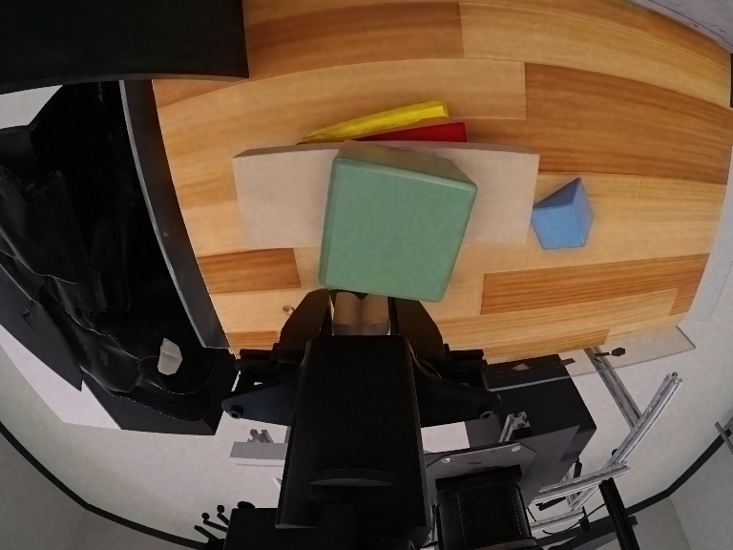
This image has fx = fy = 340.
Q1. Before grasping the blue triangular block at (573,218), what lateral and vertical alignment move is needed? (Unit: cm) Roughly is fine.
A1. Right: 11 centimetres and up: 5 centimetres

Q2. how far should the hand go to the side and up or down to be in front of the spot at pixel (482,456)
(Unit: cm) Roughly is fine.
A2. Right: 11 centimetres and down: 18 centimetres

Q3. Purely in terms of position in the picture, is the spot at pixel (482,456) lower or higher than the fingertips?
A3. Lower

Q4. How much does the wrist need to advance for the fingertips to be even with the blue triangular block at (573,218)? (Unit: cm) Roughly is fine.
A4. Around 1 centimetre

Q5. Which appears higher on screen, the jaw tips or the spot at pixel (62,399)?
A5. The jaw tips

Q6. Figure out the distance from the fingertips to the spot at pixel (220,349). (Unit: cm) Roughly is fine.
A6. Around 36 centimetres

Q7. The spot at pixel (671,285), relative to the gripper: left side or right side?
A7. Right

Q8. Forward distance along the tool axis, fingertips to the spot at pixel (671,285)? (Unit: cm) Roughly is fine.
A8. Around 3 centimetres

